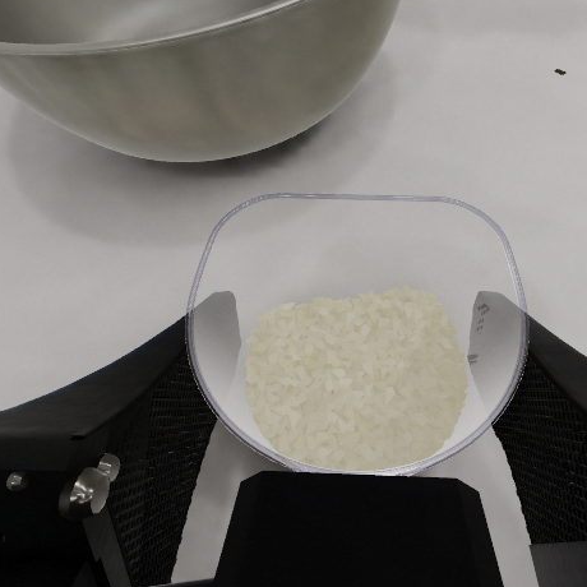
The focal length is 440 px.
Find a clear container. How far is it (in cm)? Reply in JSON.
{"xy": [468, 259], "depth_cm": 11.4}
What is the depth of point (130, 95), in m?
0.142
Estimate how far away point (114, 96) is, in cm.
14.3
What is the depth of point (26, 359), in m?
0.170
